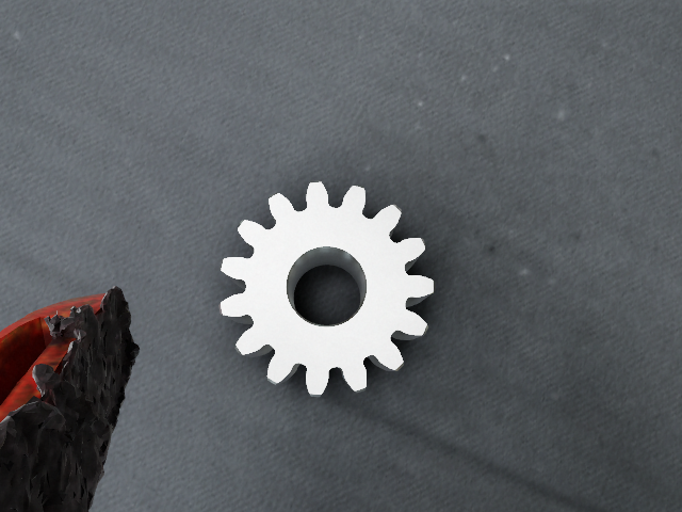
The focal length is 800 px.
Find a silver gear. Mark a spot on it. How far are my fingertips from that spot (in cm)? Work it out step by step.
Where the fingertips would meet: pixel (423, 353), depth: about 9.5 cm
Silver gear: pixel (347, 227), depth: about 15.8 cm
Ahead = object depth - fingertip depth = 15.8 - 9.5 = 6.3 cm
Right of the fingertips: about -0.8 cm
Down from the fingertips: about -1.7 cm
Distance = sqrt(ahead^2 + right^2 + down^2) = sqrt(6.3^2 + (-0.8)^2 + (-1.7)^2) = 6.6 cm
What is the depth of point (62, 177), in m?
0.184
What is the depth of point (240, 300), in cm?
15.5
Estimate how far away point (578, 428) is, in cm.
17.8
